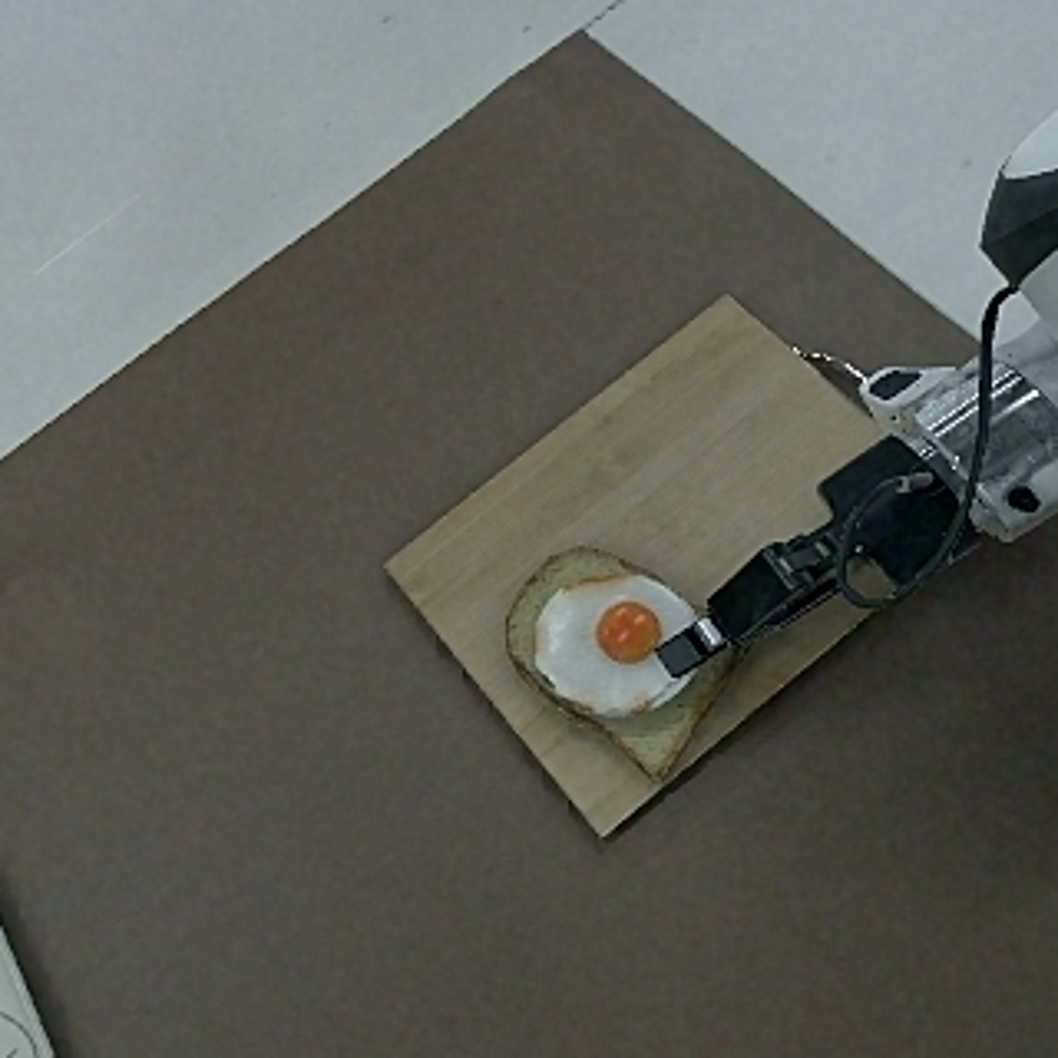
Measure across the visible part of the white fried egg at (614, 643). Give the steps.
True size: about 8.6 cm
Endpoints: (614, 576), (614, 716)
Size in pixels = 716 - 576 = 140 px
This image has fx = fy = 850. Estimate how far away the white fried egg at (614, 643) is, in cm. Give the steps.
Distance from the camera = focal length * true size / size in pixels = 850 * 8.6 / 140 = 52.2 cm
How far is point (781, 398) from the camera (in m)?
0.60
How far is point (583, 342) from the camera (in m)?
0.66
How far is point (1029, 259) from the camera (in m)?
0.34
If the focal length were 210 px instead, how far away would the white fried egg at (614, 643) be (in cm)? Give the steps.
Distance from the camera = focal length * true size / size in pixels = 210 * 8.6 / 140 = 12.9 cm
